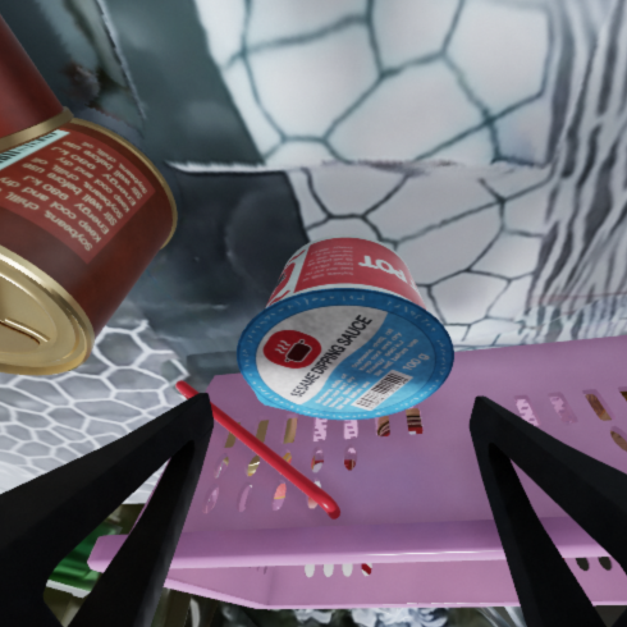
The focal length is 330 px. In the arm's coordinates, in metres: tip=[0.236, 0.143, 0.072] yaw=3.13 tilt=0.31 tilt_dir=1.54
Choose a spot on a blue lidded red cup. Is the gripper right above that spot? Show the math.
Blue lidded red cup: pixel (315, 355)
Where the gripper would land: (343, 366)
Gap right in the picture ≈ -0.010 m
Gap up in the picture ≈ 0.006 m
Picture right, in the arm's axes = (cos(yaw), sin(yaw)) = (cos(3.13), sin(3.13)) = (-1.000, 0.012)
Picture up, in the arm's axes = (-sin(yaw), cos(yaw)) = (-0.012, -1.000)
Move = gap right × picture right + gap up × picture up = -0.010 × (-1.000, 0.012) + 0.006 × (-0.012, -1.000) = (0.010, -0.006) m
Goal = tip + move = (0.236, 0.143) + (0.010, -0.006) = (0.246, 0.137) m
Distance to move = √(0.010² + (-0.006)²) = 0.012 m
Lined up (within 0.02 m)? 0.012 < 0.02, so yes
